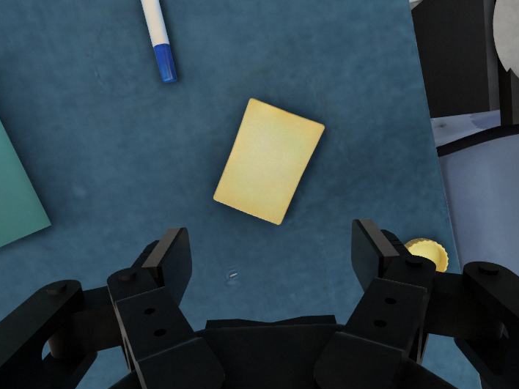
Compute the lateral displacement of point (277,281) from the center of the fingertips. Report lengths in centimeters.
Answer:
Right by 0.9 centimetres
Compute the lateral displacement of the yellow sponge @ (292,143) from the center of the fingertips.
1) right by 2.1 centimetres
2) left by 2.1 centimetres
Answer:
1) right by 2.1 centimetres
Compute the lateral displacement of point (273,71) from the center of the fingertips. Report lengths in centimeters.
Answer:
Right by 0.4 centimetres
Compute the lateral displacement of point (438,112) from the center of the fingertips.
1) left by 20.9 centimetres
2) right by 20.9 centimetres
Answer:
2) right by 20.9 centimetres
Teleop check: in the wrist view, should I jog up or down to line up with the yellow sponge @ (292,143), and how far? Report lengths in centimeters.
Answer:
Up by 1.3 centimetres
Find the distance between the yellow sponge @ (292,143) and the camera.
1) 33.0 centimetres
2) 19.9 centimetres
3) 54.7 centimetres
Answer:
1) 33.0 centimetres
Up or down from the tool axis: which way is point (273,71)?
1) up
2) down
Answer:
1) up
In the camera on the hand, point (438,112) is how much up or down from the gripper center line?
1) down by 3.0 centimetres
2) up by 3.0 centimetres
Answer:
2) up by 3.0 centimetres
